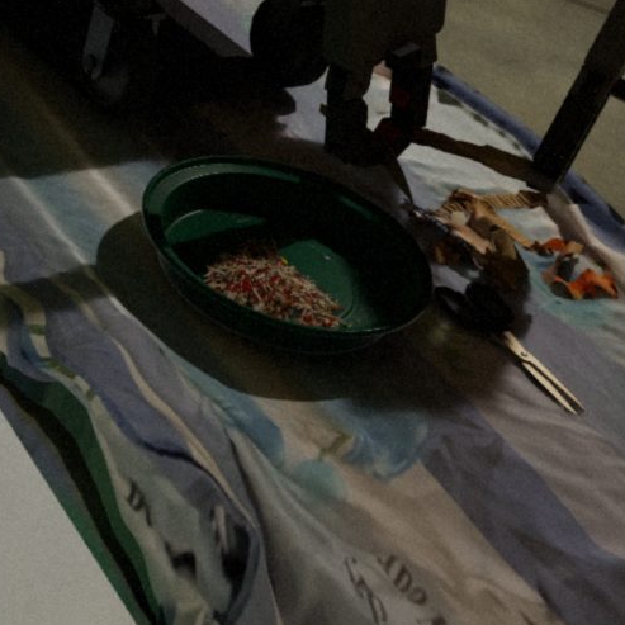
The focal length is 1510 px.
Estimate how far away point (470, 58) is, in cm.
256.4
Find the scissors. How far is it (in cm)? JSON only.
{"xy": [545, 379], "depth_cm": 178.0}
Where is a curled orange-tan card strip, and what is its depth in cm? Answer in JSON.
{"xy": [574, 288], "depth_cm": 196.9}
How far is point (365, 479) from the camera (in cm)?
154.4
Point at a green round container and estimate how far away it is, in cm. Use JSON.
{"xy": [318, 217], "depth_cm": 193.3}
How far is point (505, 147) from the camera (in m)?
2.276
